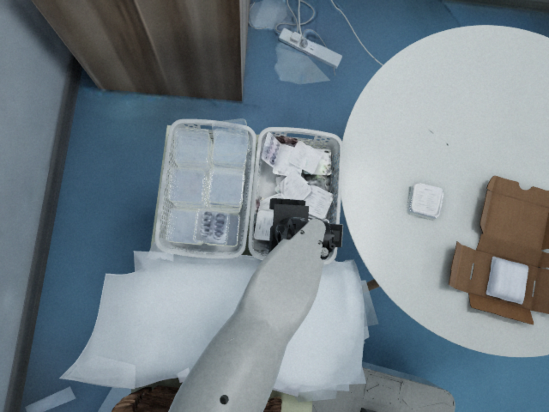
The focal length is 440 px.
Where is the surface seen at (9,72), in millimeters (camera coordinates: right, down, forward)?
(-825, -414, 1355)

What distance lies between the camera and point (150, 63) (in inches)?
61.75

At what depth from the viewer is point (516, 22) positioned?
2.00m

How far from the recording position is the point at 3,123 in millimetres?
1351

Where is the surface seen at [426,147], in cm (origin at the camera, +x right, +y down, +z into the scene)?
(35.9, -13.8, 102.7)

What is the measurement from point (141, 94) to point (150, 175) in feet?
1.15

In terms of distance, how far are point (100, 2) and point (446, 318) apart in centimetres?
122.8

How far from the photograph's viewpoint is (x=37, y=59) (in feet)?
4.96

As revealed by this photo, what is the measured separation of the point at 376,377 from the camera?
146.4cm

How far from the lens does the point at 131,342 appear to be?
0.91m

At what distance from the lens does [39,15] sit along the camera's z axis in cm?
149.4

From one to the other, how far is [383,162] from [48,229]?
1.34m

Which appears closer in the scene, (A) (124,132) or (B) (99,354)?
(B) (99,354)

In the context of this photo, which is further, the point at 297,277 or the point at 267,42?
the point at 267,42

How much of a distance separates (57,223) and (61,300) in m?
0.30

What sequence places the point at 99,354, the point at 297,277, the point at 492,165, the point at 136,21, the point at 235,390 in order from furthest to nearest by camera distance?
the point at 136,21 > the point at 492,165 > the point at 99,354 > the point at 297,277 > the point at 235,390

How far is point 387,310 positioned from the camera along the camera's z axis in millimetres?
1751
